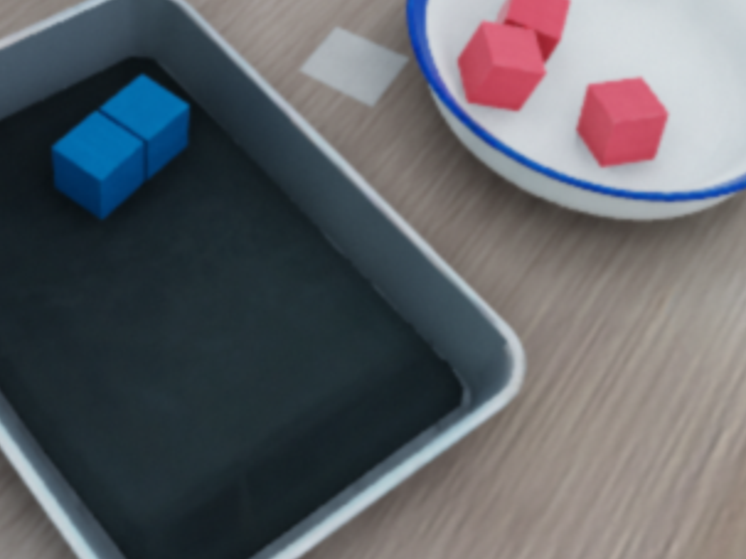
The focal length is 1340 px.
I need the width of the red block at (629, 129).
32 mm

What's the camera's distance to the blue block at (166, 139)?
427 mm

